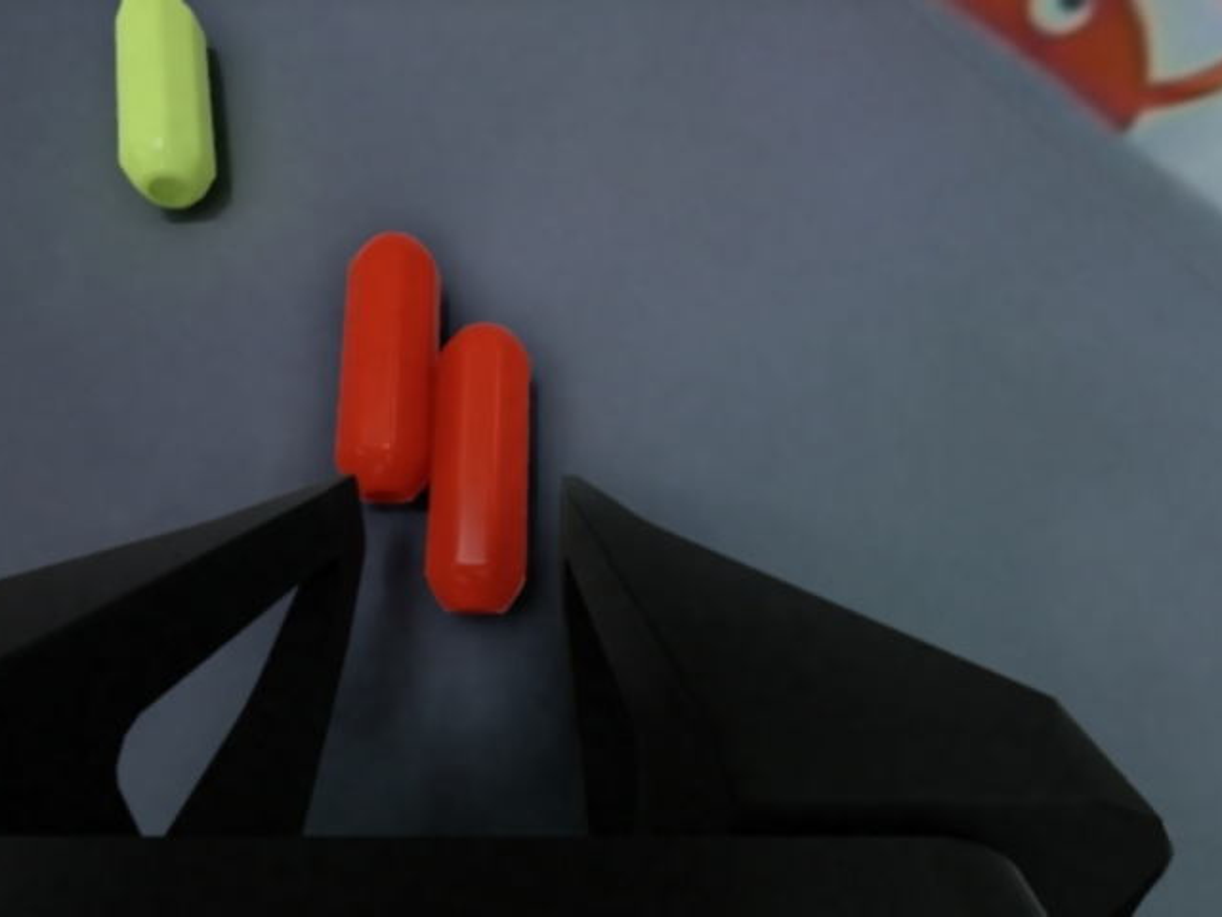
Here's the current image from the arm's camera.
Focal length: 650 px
| the red stick at (491, 384) width (real) | 1.7 centimeters |
| the red stick at (491, 384) major axis length | 5.4 centimeters |
| the red stick at (491, 384) camera depth | 12.0 centimeters |
